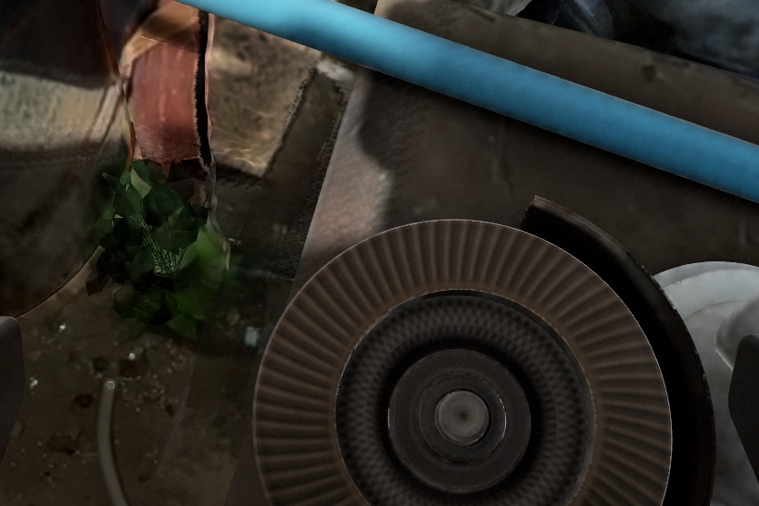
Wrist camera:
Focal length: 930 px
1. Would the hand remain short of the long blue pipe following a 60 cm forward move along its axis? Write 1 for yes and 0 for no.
0
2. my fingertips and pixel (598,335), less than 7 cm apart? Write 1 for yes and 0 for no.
0
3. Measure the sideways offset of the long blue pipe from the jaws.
Should be 5.9 cm right.
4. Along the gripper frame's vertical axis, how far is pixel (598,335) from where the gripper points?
You'd move 5.6 cm down.
